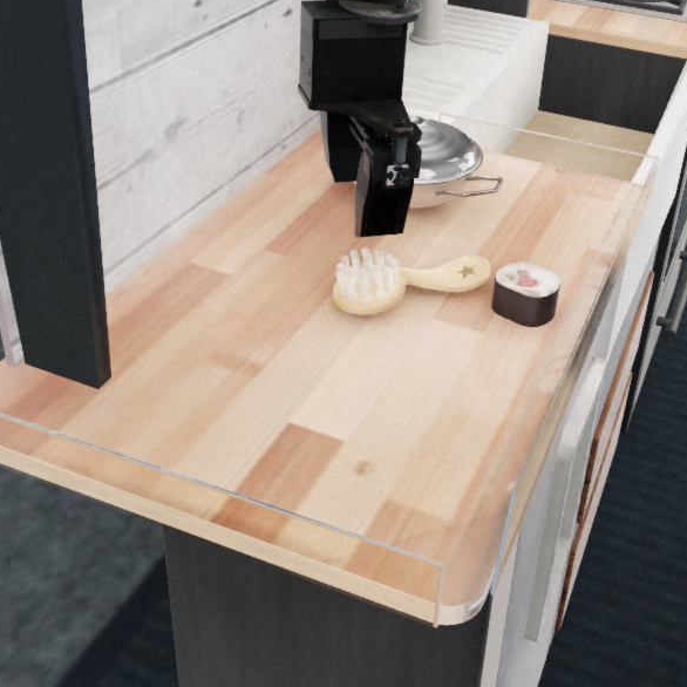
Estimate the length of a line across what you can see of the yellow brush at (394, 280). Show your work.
Physical size ≈ 8.5 cm
Endpoints: (337, 280), (486, 280)
Size in pixels = 486 − 337 = 149 px
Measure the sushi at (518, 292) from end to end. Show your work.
Physical size ≈ 3.5 cm
Endpoints: (493, 288), (558, 299)
Size in pixels = √((558 − 493)² + (299 − 288)²) = 66 px
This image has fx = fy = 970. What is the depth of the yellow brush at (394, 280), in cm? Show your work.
Distance = focal length × physical size / size in pixels = 970 × 8.5 / 149 = 55.3 cm
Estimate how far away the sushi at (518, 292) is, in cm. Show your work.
Distance = focal length × physical size / size in pixels = 970 × 3.5 / 66 = 51.4 cm
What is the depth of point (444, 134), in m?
0.634
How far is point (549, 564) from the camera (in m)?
0.596
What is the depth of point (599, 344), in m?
0.651
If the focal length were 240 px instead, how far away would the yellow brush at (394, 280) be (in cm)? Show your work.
Distance = focal length × physical size / size in pixels = 240 × 8.5 / 149 = 13.7 cm
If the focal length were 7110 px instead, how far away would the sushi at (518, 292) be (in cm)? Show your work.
Distance = focal length × physical size / size in pixels = 7110 × 3.5 / 66 = 377.0 cm
